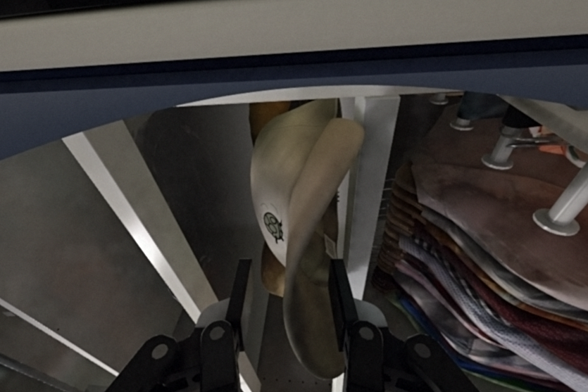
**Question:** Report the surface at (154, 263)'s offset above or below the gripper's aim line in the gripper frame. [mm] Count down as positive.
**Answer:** 76

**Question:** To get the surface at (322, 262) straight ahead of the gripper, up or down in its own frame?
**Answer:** down

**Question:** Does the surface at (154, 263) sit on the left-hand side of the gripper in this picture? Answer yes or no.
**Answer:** Yes

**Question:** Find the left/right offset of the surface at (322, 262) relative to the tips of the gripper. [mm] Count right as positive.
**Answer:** 35

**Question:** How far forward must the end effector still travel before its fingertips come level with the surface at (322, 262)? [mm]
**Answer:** 106

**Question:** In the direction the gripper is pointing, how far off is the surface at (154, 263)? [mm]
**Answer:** 83

